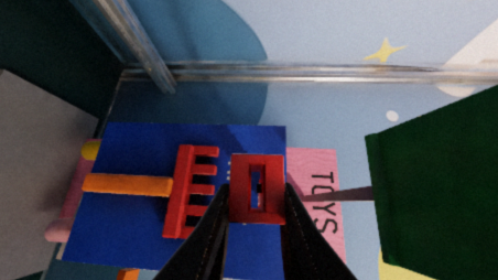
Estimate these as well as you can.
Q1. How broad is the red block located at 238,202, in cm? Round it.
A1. I'd estimate 3 centimeters.

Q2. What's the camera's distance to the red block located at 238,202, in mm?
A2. 89 millimeters, roughly.

